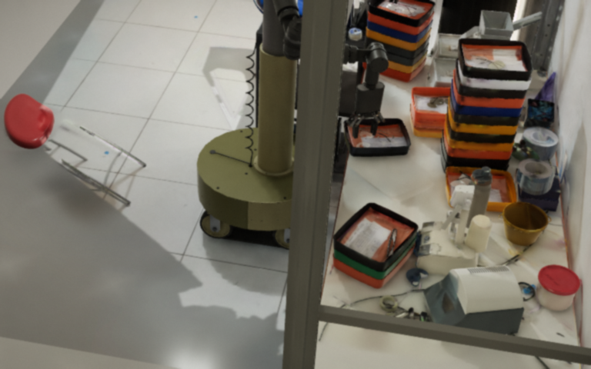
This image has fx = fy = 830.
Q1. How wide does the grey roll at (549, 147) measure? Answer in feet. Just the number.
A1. 0.5

